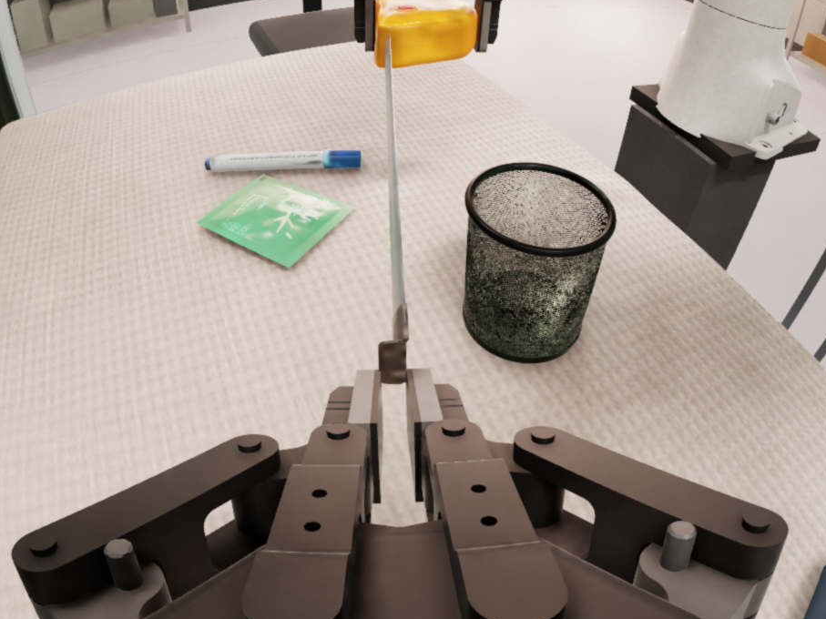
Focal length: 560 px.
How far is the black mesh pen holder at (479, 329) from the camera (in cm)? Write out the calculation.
True size ≈ 12.1 cm
Edges: (537, 363), (541, 163)
Apparent size = √((541 - 537)² + (363 - 163)²) = 200 px
Distance = focal length · true size / apparent size = 560 · 12.1 / 200 = 33.9 cm
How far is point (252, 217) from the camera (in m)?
0.421
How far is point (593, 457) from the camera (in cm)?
10.1
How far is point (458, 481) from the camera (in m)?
0.087
